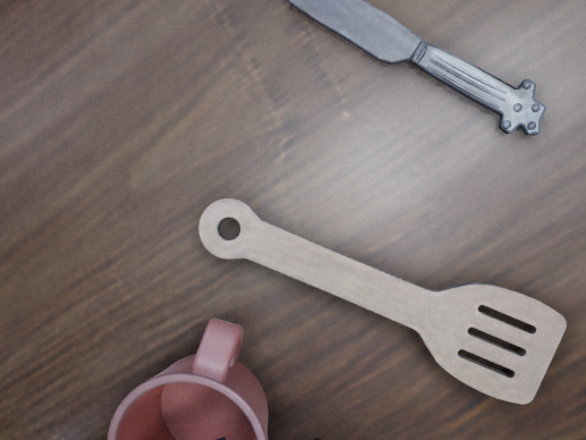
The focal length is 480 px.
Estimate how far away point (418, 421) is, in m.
0.210
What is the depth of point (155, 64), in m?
0.198
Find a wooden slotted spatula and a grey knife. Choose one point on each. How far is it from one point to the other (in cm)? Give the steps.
Wooden slotted spatula: pixel (308, 260), depth: about 19.6 cm
Grey knife: pixel (372, 41), depth: about 18.7 cm
Offset across the image: about 8.9 cm
Depth offset = 19.6 - 18.7 = 0.9 cm
Total distance = sqrt(offset across the image^2 + depth offset^2) = sqrt(8.9^2 + 0.9^2) = 8.9 cm
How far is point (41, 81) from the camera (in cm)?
20.3
